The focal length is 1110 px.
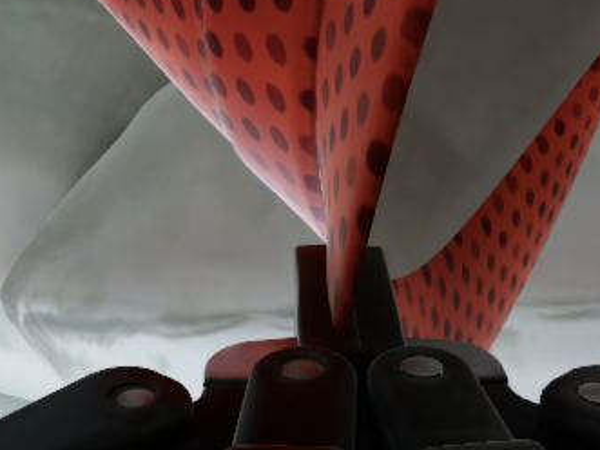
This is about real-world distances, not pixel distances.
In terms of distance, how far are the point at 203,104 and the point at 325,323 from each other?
67 mm

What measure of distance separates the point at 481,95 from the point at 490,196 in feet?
0.10

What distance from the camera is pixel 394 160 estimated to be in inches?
10.28

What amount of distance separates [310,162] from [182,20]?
0.118ft

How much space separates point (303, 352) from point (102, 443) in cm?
2.7

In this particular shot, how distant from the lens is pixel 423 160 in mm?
266

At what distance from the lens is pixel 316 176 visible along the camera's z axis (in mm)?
168

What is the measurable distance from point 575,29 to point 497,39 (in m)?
0.02

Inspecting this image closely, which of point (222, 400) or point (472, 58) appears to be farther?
point (472, 58)

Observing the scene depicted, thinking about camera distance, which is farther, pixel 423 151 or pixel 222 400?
pixel 423 151

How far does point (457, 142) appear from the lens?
274 millimetres

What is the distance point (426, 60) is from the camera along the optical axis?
11.16 inches

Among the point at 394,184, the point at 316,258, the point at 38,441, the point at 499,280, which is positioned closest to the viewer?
the point at 38,441

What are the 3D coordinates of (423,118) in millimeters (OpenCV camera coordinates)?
(30, -26, 274)

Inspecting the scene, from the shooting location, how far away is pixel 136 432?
0.362 ft

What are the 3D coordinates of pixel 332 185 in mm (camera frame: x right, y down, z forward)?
(4, -5, 143)

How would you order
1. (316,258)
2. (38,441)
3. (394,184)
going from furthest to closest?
(394,184) > (316,258) > (38,441)

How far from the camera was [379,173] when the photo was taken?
0.12m

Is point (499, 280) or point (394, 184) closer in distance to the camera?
point (394, 184)

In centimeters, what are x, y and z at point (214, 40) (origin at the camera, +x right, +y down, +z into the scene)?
(-1.3, -2.9, 17.3)

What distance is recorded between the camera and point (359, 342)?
134 millimetres

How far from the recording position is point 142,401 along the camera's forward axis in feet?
0.38

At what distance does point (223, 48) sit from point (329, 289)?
4.7 centimetres
